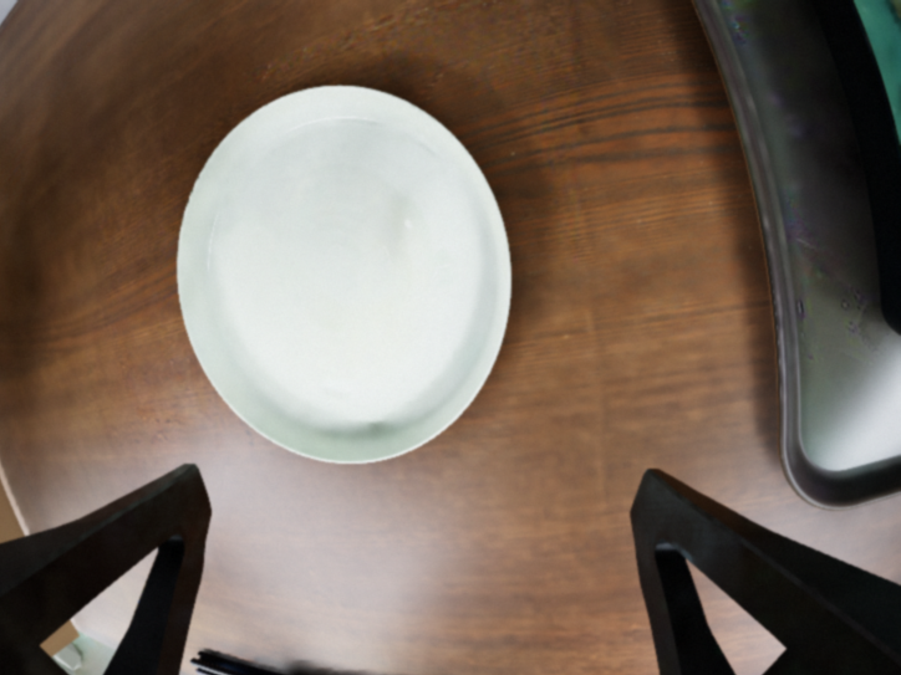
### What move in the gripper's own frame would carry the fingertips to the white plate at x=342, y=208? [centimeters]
3.9 centimetres to the left / 3.2 centimetres up / 16.3 centimetres forward

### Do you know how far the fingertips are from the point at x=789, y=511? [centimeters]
21.7 centimetres

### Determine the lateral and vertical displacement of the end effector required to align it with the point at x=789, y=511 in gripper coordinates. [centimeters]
18.9 centimetres to the right / 8.7 centimetres down

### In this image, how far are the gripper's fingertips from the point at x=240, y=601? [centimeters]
33.0 centimetres

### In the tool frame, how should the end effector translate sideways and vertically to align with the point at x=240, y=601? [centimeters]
14.8 centimetres to the left / 26.1 centimetres down

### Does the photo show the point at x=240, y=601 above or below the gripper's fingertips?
below

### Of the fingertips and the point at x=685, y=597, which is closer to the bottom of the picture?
the point at x=685, y=597

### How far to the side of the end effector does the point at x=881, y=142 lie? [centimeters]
18.0 centimetres to the right

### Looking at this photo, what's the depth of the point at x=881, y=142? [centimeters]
11.4 centimetres

